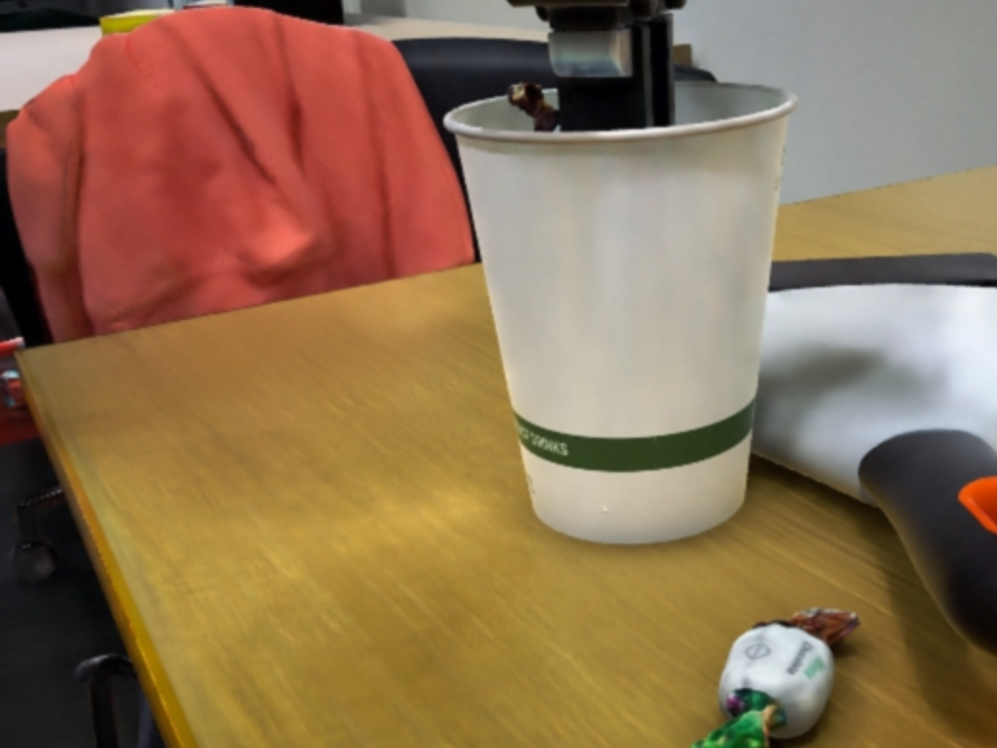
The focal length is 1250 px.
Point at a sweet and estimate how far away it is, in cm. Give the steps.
Pixel: (795, 685)
Endpoints: (725, 663), (824, 707)
Size in the image = sqrt((824 - 725)**2 + (707 - 663)**2) = 108 px
True size ~ 2.1 cm
Distance = focal length * true size / size in the image = 1250 * 2.1 / 108 = 24.3 cm
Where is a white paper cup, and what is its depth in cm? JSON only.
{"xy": [625, 344], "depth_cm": 29.7}
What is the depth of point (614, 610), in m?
0.293
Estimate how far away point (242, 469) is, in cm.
38.4
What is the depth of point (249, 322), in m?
0.534
